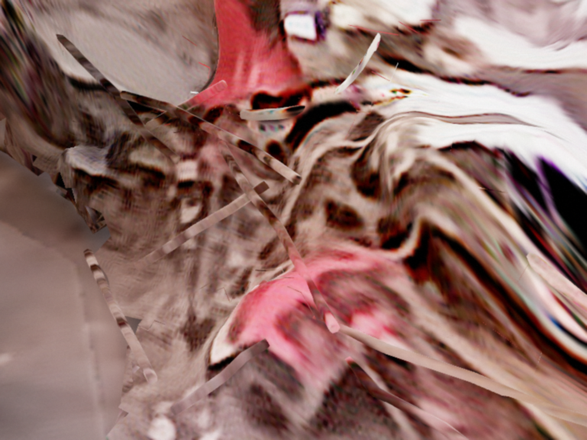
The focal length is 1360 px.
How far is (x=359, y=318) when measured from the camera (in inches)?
23.55

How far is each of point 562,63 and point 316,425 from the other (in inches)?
8.49

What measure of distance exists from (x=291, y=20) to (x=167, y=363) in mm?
191

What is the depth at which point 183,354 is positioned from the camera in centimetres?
64.4

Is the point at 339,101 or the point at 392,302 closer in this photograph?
the point at 392,302

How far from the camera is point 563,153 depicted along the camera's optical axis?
60.2 cm

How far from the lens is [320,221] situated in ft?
2.12

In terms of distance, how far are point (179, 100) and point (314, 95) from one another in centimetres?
10.4

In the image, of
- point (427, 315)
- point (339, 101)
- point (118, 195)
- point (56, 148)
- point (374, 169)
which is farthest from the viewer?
point (56, 148)

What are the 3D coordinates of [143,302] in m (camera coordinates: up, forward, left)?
(-0.041, 0.679, 0.075)

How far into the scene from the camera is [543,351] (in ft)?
1.90

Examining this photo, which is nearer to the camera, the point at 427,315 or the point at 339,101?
the point at 427,315

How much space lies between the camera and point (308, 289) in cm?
61.0

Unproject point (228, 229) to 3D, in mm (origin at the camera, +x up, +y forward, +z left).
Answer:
(-5, 679, 32)

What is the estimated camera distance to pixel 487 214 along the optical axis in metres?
0.59

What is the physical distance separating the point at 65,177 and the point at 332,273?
0.21 metres

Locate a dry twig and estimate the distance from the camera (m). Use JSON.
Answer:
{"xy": [125, 95], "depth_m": 0.749}

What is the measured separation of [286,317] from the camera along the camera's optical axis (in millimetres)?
604

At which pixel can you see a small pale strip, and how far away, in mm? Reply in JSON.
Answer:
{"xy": [274, 114], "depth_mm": 699}
